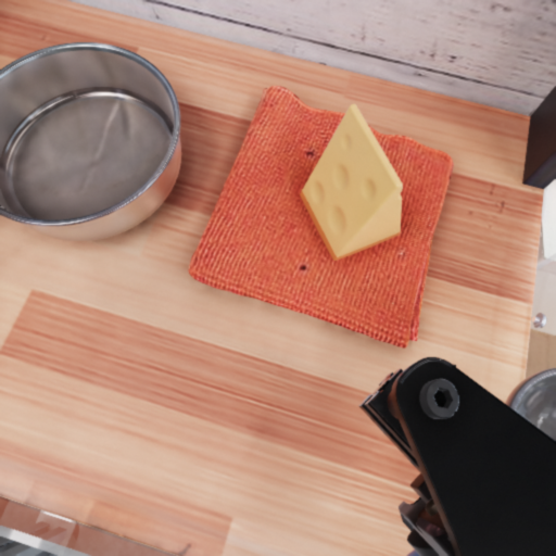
[request] What's the depth to the orange napkin at (369, 294)?
[reply] Approximately 19.3cm.
[request] Report the depth value at the silver metal saucepan at (68, 121).
[reply] Around 22.9cm.
[request] The surface at (138, 178): how much farther than the surface at (313, 441)?
[reply] That's about 4.0cm.
[request] Checking: how far is the surface at (313, 339) from my camera right now?
[reply] The depth is 19.3cm.
[request] How far into the scene is the surface at (294, 103), counting from the camera?
[reply] 21.9cm.
[request] The surface at (241, 508) is how far from the camera?
[reply] That's 17.0cm.
[request] Less than 10cm from the camera: is that where the surface at (439, 225) is? (yes/no)
[reply] No.
